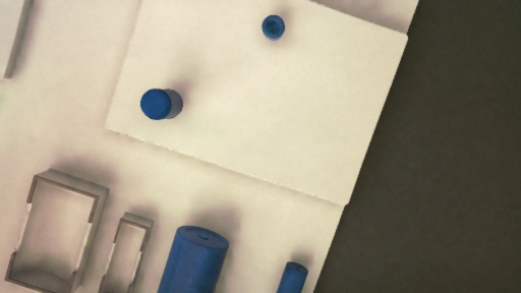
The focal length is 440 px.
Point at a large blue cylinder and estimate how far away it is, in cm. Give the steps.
Pixel: (201, 275)
Edges: (168, 256), (220, 272)
Size in the image = √((220 - 168)² + (272 - 256)²) = 54 px
Actual size ≈ 3.2 cm
Depth = focal length · actual size / size in the image = 440 · 3.2 / 54 = 26.1 cm
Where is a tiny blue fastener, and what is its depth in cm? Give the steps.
Pixel: (276, 32)
Edges: (273, 15), (273, 40)
Size in the image = 40 - 15 = 25 px
Actual size ≈ 1.3 cm
Depth = focal length · actual size / size in the image = 440 · 1.3 / 25 = 22.9 cm
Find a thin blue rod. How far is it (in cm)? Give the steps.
Pixel: (292, 284)
Edges: (281, 276), (304, 283)
Size in the image = √((304 - 281)² + (283 - 276)²) = 24 px
Actual size ≈ 1.4 cm
Depth = focal length · actual size / size in the image = 440 · 1.4 / 24 = 25.7 cm
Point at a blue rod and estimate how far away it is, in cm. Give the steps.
Pixel: (159, 100)
Edges: (161, 89), (161, 119)
Size in the image = 119 - 89 = 30 px
Actual size ≈ 1.5 cm
Depth = focal length · actual size / size in the image = 440 · 1.5 / 30 = 22.0 cm
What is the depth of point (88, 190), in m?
0.259
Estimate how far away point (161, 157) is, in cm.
27.4
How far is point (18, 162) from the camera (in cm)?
27.3
